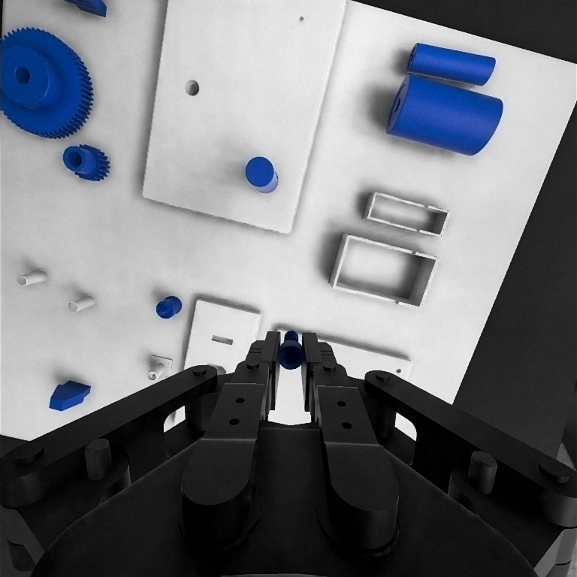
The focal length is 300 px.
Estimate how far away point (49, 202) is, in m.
0.221
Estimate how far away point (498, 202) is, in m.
0.216
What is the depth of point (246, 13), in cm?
18.2
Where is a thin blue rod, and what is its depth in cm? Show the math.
Position in the image: (447, 58)
Opposite edges: (409, 56), (492, 73)
Size in the image = √((492 − 409)² + (73 − 56)²) = 85 px
Actual size ≈ 5.2 cm
Depth = focal length × actual size / size in the image = 300 × 5.2 / 85 = 18.4 cm
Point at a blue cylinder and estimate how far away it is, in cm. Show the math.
Position in the image: (268, 180)
Opposite edges: (252, 184), (271, 165)
Size in the image = √((271 − 252)² + (184 − 165)²) = 27 px
Actual size ≈ 1.5 cm
Depth = focal length × actual size / size in the image = 300 × 1.5 / 27 = 16.7 cm
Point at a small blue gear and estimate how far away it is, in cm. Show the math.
Position in the image: (90, 167)
Opposite edges: (81, 177), (91, 146)
Size in the image = √((91 − 81)² + (177 − 146)²) = 33 px
Actual size ≈ 2.3 cm
Depth = focal length × actual size / size in the image = 300 × 2.3 / 33 = 20.9 cm
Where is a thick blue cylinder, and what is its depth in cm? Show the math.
Position in the image: (470, 110)
Opposite edges: (392, 102), (495, 130)
Size in the image = √((495 − 392)² + (130 − 102)²) = 107 px
Actual size ≈ 6.3 cm
Depth = focal length × actual size / size in the image = 300 × 6.3 / 107 = 17.7 cm
